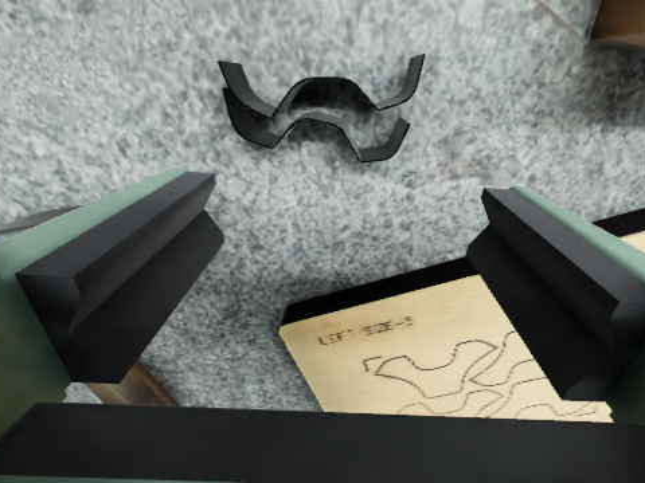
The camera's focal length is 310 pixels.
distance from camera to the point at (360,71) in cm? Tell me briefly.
Its depth is about 12.4 cm.
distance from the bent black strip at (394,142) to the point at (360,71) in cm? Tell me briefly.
Roughly 3.2 cm in a straight line.
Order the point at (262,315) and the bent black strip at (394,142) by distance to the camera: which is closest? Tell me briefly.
The bent black strip at (394,142) is in front.
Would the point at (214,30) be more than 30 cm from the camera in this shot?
No.
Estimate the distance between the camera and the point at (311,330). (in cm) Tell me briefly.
It's roughly 16.6 cm from the lens.
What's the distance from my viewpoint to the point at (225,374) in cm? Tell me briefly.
Somewhere near 21.3 cm.
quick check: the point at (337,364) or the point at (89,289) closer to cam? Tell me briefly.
The point at (89,289) is closer to the camera.
